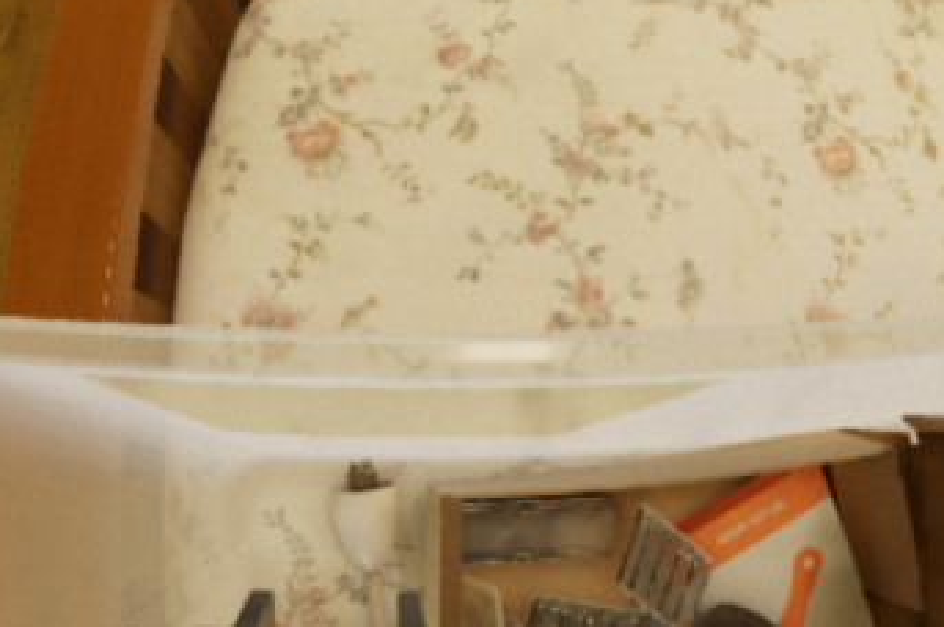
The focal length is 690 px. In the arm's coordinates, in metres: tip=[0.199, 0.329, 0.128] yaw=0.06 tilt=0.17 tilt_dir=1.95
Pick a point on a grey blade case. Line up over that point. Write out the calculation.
Grey blade case: pixel (576, 518)
Where the gripper would land: (375, 544)
Offset right in the picture: about 0.110 m
Offset up in the picture: about 0.009 m
Picture right, in the arm's axes = (cos(yaw), sin(yaw)) = (cos(0.06), sin(0.06)) = (0.998, 0.060)
Picture up, in the arm's axes = (-sin(yaw), cos(yaw)) = (-0.060, 0.998)
Move = offset right * picture right + offset up * picture up = 0.110 * (0.998, 0.060) + 0.009 * (-0.060, 0.998) = (0.109, 0.016) m
Target = tip + move = (0.199, 0.329) + (0.109, 0.016) = (0.308, 0.345) m
Distance to move = sqrt(0.109^2 + 0.016^2) = 0.110 m
Already lined up (within 0.02 m)? 0.110 >= 0.02, so no
